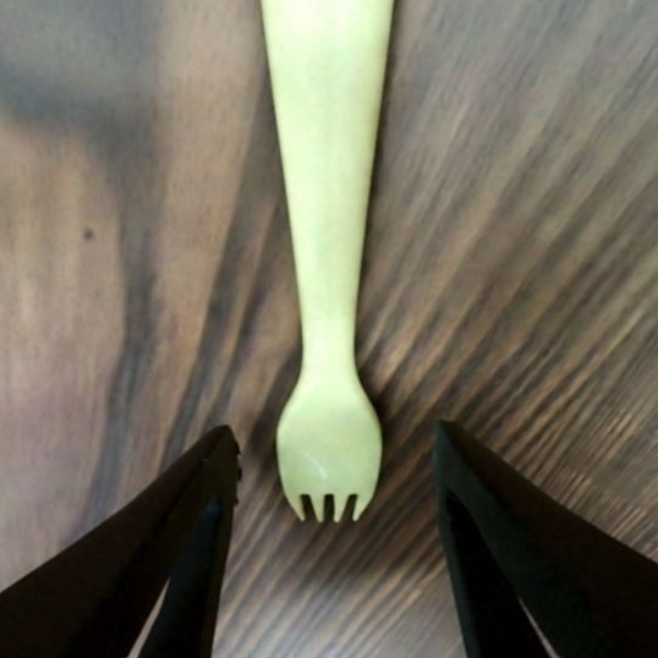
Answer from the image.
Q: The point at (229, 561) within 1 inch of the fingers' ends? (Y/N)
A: N
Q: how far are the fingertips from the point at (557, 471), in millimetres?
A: 67 millimetres
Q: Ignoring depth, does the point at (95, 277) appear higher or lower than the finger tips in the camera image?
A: higher
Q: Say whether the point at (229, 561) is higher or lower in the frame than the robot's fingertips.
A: lower
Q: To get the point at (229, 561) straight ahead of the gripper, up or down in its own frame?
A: down
